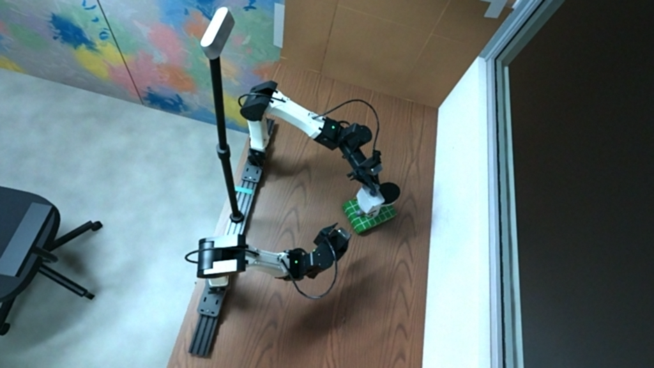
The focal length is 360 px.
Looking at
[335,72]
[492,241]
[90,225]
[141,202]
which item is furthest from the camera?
[141,202]

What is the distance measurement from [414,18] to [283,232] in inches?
38.48

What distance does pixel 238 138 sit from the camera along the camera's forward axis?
94.09 inches

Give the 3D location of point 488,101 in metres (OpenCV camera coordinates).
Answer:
(0.626, -0.321, 1.409)

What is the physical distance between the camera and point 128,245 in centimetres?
198.6

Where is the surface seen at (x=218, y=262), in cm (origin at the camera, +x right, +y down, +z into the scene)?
(-26.4, 18.9, 87.8)

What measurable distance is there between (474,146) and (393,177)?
0.385 metres

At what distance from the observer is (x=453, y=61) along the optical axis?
1557 millimetres

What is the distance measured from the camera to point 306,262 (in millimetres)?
1043

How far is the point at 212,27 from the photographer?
1.843 feet

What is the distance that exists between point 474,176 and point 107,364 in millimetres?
1869

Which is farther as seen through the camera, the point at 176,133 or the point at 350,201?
the point at 176,133

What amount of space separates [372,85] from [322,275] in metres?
0.953

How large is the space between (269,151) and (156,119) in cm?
119.7

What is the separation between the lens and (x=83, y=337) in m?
1.770

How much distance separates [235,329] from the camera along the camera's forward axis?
123.6cm

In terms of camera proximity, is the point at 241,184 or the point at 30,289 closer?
the point at 241,184

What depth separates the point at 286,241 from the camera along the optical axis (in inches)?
55.06

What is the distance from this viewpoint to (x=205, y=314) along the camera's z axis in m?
1.198

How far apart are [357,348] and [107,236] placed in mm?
1514

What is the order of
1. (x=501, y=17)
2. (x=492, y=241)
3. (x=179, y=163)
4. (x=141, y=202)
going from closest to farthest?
(x=492, y=241) < (x=501, y=17) < (x=141, y=202) < (x=179, y=163)

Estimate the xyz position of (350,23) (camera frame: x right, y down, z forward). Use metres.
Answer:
(0.096, -0.659, 1.493)

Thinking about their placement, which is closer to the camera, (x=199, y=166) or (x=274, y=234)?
(x=274, y=234)
